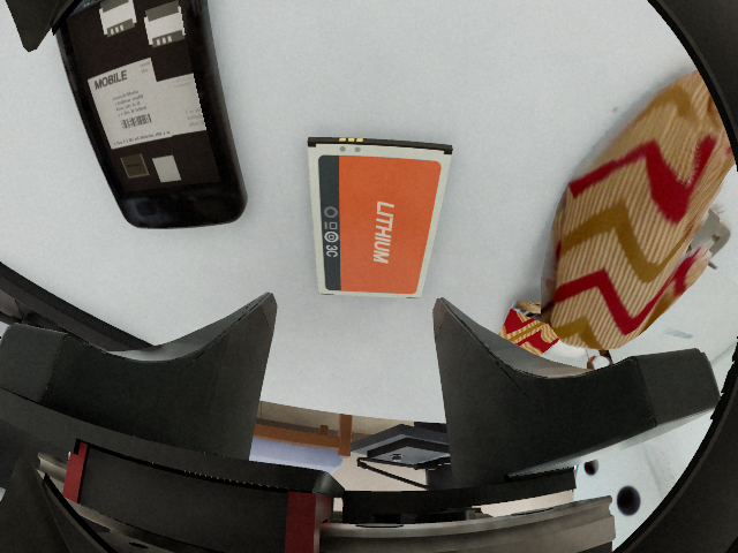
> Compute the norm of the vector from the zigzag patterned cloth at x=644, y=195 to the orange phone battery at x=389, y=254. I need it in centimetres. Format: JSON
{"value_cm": 11.4}
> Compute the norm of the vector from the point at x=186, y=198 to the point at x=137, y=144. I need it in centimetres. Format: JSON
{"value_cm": 3.3}
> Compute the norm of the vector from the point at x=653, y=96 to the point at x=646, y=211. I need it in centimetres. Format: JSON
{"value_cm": 5.0}
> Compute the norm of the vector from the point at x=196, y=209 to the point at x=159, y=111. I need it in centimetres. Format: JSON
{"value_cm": 4.6}
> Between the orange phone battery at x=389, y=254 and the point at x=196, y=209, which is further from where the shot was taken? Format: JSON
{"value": "orange phone battery at x=389, y=254"}
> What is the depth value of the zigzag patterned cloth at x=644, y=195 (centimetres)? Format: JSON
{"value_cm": 9.8}
